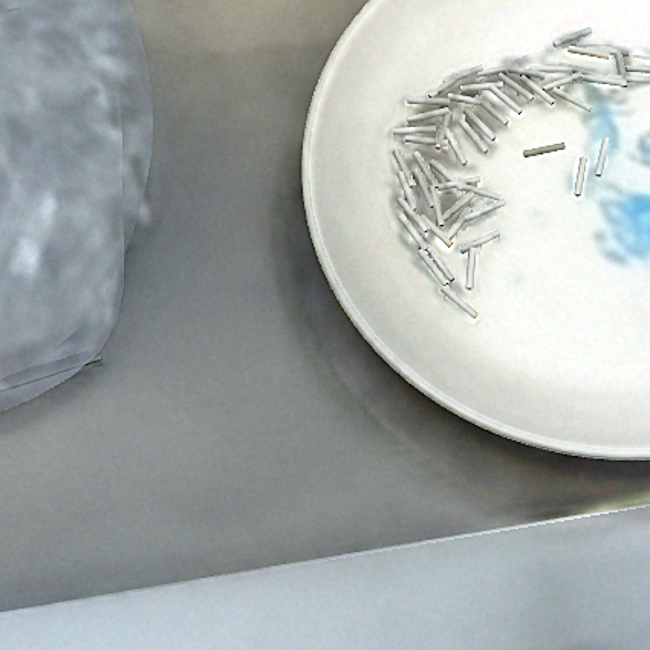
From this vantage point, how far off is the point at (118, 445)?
24.5 centimeters

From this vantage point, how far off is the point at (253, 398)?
24.7 centimeters

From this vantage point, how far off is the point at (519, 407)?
23.3 centimeters

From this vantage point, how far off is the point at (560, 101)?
26.4 centimeters

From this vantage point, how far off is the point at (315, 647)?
21.6 centimeters

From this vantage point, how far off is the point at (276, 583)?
22.1 centimeters

